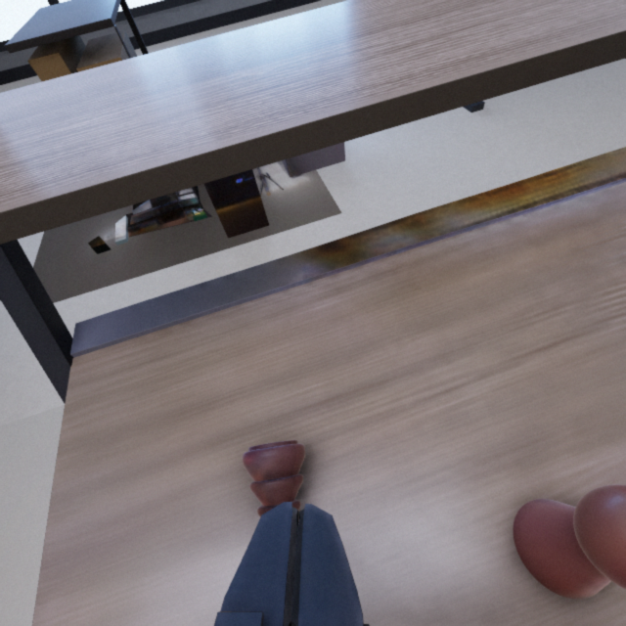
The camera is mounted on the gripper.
Looking at the spot at (554, 553) and the spot at (133, 618), the one further back is the spot at (133, 618).
From the viewpoint of this photo, the spot at (295, 24) is 27.3 centimetres away.
The depth at the spot at (77, 502) is 19.9 centimetres.
